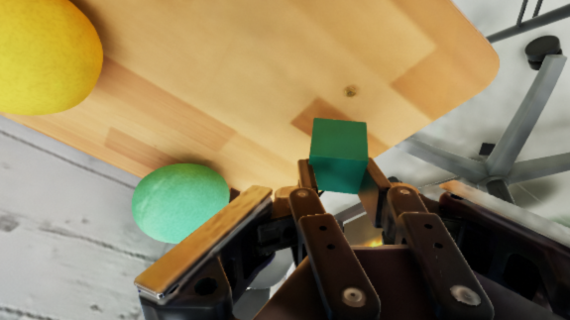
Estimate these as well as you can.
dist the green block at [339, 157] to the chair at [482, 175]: 34.7 in
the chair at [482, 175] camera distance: 33.6 in
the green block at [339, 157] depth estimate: 5.9 in
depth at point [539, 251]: 3.6 in
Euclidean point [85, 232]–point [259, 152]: 5.7 in
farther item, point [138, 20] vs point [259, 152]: point [259, 152]
